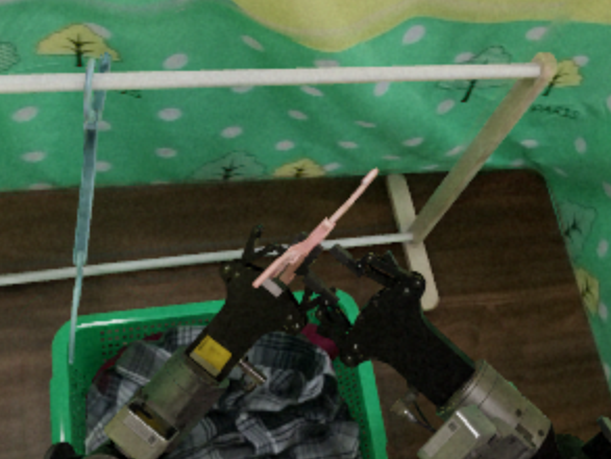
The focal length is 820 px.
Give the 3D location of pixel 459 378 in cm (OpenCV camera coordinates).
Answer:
(12.2, 11.7, 63.7)

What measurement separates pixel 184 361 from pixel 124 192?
0.486 meters

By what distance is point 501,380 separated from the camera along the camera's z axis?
637mm

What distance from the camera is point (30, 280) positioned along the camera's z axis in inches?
42.63

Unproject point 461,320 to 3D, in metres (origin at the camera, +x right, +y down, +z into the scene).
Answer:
(0.231, 0.134, 1.186)

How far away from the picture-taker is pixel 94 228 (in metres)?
1.148

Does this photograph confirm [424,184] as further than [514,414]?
Yes

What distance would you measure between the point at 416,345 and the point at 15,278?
615 millimetres

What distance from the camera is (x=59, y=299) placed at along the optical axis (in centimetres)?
110.1

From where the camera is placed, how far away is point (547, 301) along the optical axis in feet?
4.018

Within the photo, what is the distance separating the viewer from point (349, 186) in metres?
1.245

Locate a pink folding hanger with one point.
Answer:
(315,236)

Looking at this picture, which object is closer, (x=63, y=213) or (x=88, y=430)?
(x=88, y=430)

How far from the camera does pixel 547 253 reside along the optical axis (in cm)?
126.0

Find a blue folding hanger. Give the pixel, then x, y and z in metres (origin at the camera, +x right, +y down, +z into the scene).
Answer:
(88, 167), at (-0.192, -0.057, 0.788)

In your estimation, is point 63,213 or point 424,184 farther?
point 424,184

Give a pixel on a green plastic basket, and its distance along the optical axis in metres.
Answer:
[370, 407], 0.996 metres

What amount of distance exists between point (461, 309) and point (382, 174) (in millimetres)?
244

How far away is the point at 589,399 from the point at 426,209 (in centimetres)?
37.6

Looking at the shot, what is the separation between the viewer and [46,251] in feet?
3.688
